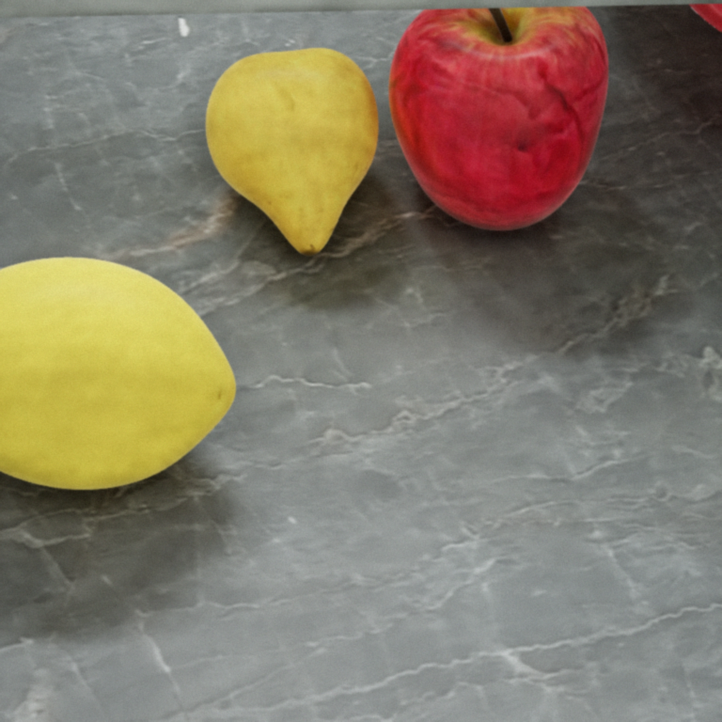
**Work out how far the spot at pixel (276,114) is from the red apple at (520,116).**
~7.5 centimeters

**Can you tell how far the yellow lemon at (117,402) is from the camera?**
~82.4 centimeters

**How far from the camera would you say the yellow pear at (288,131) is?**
~90.8 centimeters

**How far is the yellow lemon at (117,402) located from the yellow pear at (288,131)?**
~12.7 centimeters

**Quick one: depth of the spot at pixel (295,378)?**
~90.0 centimeters

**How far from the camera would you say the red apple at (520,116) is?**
~90.3 centimeters

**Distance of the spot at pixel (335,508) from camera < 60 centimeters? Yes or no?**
no

